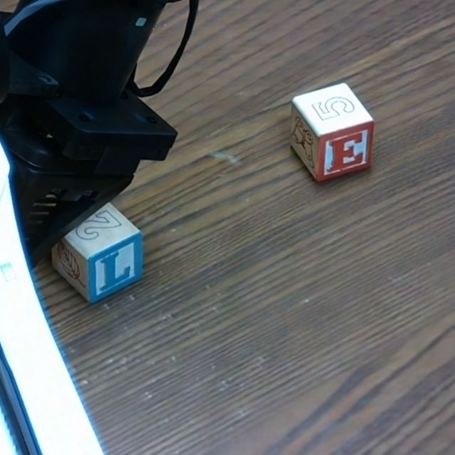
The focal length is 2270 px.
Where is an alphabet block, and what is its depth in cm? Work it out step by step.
Pixel: (332, 134)
Edges: (320, 89), (344, 173)
Size in pixels = √((344 - 320)² + (173 - 89)²) = 87 px
Real size ≈ 4.2 cm
Distance = focal length × real size / size in pixels = 2270 × 4.2 / 87 = 109.6 cm
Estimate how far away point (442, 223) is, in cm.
107.5
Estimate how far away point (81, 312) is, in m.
1.033
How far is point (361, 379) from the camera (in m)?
1.003
